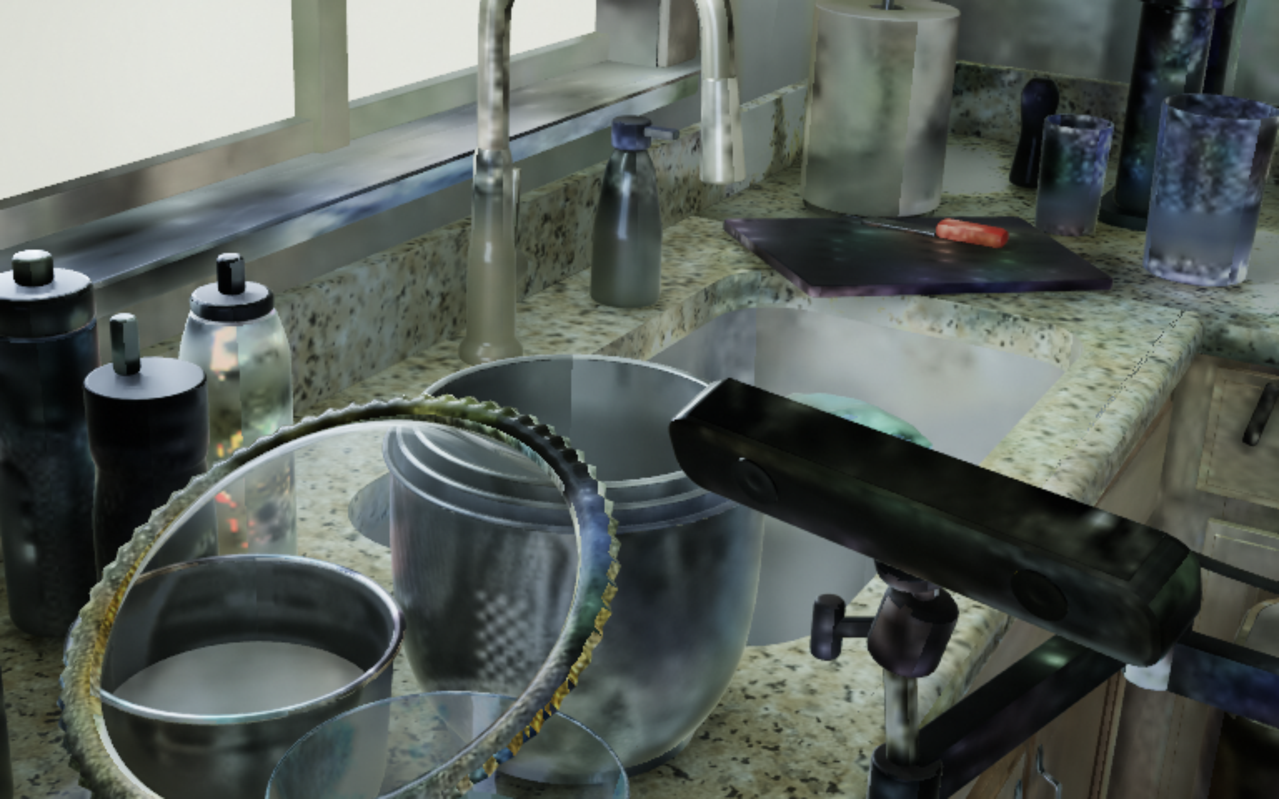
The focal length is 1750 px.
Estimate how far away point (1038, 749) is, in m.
1.51
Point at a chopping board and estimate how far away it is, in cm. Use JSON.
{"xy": [843, 270], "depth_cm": 185.9}
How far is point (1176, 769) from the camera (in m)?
1.98
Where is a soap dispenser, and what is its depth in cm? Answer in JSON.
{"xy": [635, 227], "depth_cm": 172.7}
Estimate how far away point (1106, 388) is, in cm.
161.0
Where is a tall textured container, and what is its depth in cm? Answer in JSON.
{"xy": [1194, 167], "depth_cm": 185.9}
